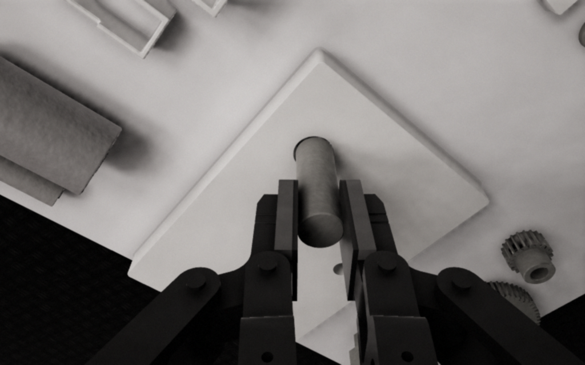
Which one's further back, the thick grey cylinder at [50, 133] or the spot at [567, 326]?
The spot at [567, 326] sits farther back.
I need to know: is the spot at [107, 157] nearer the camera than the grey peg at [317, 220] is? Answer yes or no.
no
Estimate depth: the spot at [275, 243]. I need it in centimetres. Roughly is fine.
Somewhere near 13cm.
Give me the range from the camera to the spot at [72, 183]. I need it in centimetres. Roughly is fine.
17cm from the camera.
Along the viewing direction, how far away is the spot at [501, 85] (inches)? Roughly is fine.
The camera is 7in from the spot at [501, 85].
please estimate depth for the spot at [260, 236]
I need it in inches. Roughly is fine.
Close to 5in.
